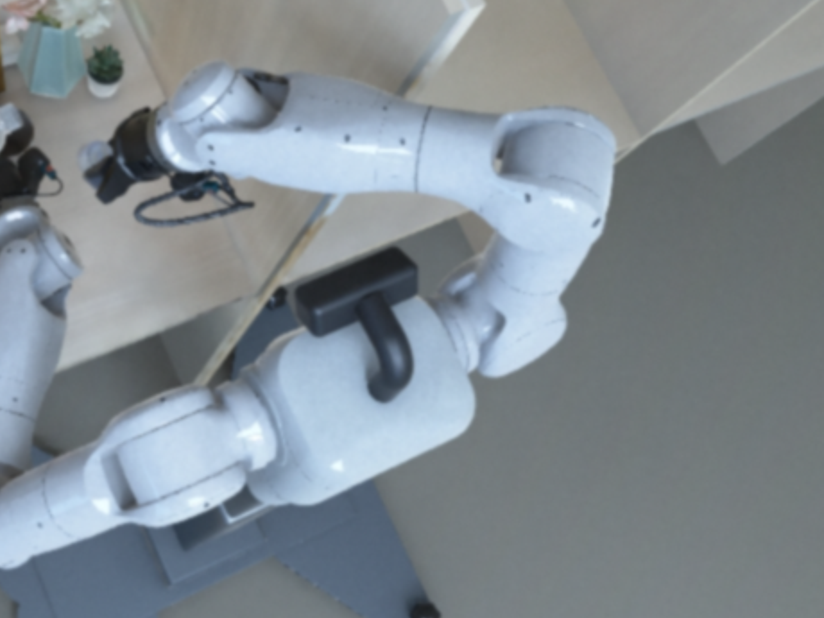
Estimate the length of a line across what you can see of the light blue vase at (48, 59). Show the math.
True span ≈ 10.2 cm
Opposite edges: (18, 55), (83, 64)
Span in pixels = √((83 − 18)² + (64 − 55)²) = 66 px
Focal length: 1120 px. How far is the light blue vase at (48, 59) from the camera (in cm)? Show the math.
Distance = focal length × true span / span in pixels = 1120 × 10.2 / 66 = 173.1 cm
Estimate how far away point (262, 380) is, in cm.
114.2
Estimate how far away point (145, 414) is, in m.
1.098
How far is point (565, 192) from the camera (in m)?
0.970
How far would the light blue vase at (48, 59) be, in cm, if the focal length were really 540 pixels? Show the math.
Distance = focal length × true span / span in pixels = 540 × 10.2 / 66 = 83.5 cm
